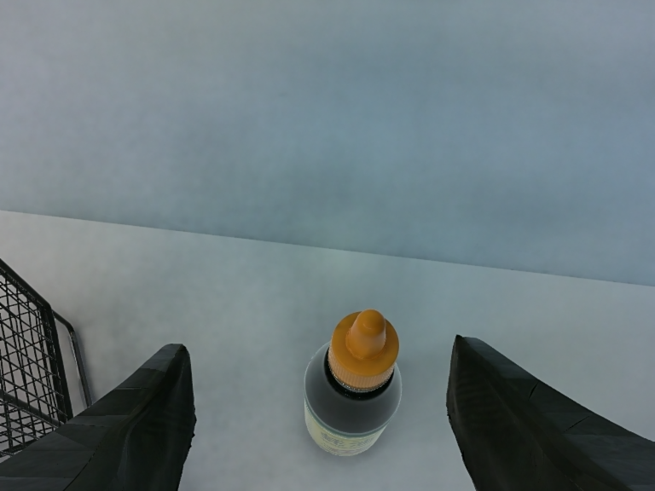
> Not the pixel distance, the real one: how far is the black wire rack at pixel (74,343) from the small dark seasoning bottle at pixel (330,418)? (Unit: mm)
218 mm.
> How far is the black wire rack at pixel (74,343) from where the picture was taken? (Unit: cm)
36.4 cm.
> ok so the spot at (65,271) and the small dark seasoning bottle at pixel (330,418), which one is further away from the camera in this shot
The spot at (65,271).
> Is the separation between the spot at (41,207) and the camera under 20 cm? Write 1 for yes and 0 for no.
0
